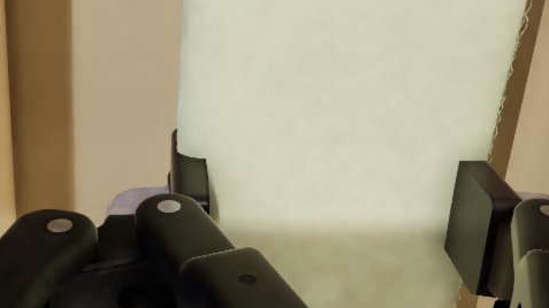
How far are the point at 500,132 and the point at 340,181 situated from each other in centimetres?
32.2

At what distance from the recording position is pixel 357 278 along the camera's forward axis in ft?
0.526

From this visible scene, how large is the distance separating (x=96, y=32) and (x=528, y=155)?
0.715ft

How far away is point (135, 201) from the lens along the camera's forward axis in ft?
0.427

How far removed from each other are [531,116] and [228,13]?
0.608ft

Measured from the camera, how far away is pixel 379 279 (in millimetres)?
161

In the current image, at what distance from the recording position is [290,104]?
140 millimetres

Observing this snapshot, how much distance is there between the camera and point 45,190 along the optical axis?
385 mm

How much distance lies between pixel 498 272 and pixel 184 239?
6.3 centimetres

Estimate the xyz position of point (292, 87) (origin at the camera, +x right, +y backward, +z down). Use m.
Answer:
(0.004, -0.139, -0.013)

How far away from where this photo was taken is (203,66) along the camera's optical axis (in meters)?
0.135

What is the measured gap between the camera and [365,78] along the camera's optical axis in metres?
0.140

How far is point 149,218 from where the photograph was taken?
114 mm

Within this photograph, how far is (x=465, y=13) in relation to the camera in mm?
137

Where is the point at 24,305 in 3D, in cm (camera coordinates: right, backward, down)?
(-3.4, -9.3, 2.1)

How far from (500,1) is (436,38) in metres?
0.013

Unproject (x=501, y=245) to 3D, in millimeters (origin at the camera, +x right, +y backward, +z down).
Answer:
(42, -135, 17)
